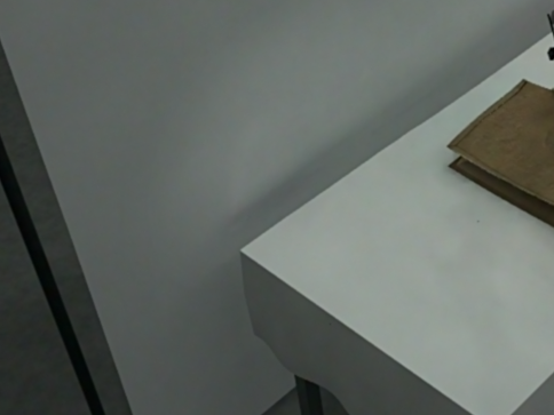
Prompt: Compare the depth of point (x=0, y=351) and point (x=252, y=310); which is closer to the camera? Reply in plain English.
Response: Of point (x=0, y=351) and point (x=252, y=310), the lower depth value goes to point (x=252, y=310).

Prompt: Please determine how far apart point (x=0, y=351) and point (x=543, y=122) are. [metres] Reply in plain English.
Response: The vector from point (x=0, y=351) to point (x=543, y=122) has a length of 1.70 m.

Prompt: Does point (x=543, y=122) fall at a range of less than 4.1 m from the camera? (Y/N)
Response: Y.

